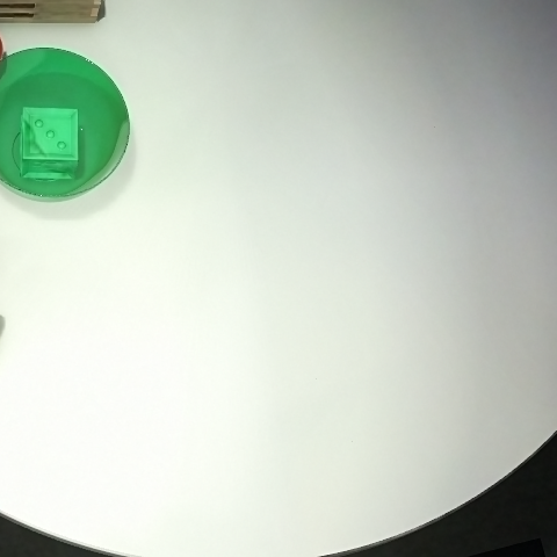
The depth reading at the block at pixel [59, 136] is 1.35 m.
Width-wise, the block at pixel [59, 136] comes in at 0.06 m.
